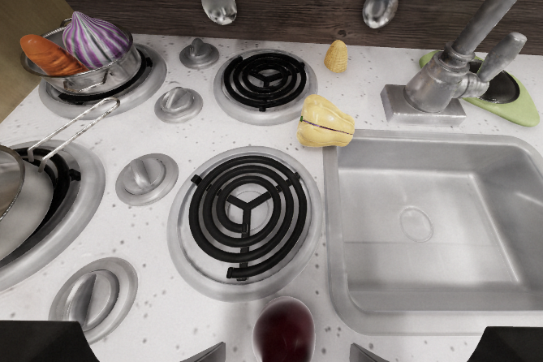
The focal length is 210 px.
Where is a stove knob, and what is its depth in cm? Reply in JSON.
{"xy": [95, 300], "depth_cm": 14.2}
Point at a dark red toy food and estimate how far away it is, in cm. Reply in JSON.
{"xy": [275, 330], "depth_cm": 11.8}
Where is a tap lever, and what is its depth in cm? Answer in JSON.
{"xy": [501, 59], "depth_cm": 20.0}
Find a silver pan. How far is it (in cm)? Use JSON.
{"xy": [10, 199], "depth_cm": 16.3}
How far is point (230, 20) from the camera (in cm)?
28.2
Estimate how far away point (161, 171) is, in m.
0.192
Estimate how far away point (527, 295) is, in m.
0.211
